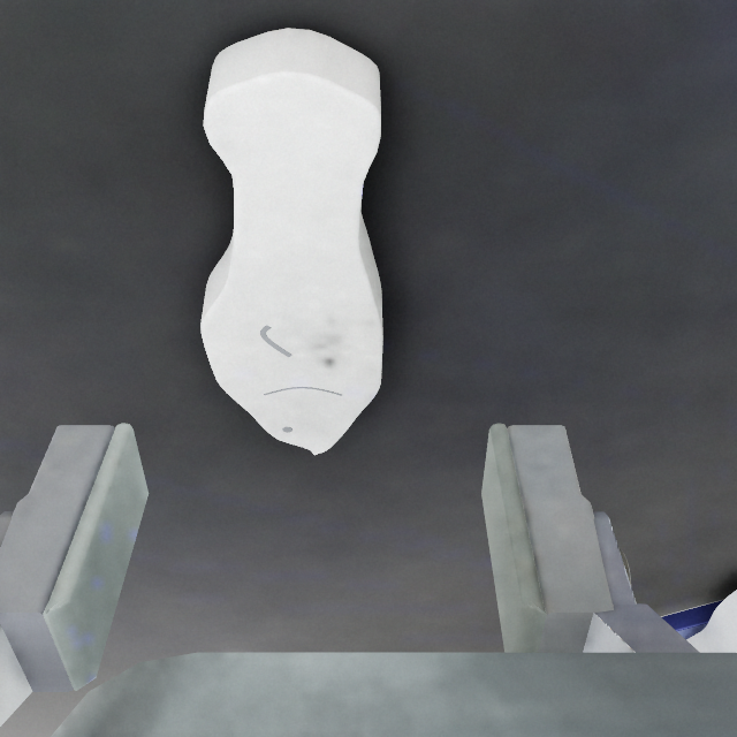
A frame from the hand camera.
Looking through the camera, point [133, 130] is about 0.13 m away.
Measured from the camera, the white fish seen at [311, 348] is 0.16 m away.
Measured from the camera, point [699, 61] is 0.12 m away.
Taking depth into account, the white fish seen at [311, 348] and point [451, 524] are 0.11 m apart.
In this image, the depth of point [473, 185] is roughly 0.14 m.
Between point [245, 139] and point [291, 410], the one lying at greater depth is point [291, 410].
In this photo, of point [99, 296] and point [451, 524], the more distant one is point [451, 524].
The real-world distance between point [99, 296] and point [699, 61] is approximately 0.12 m.
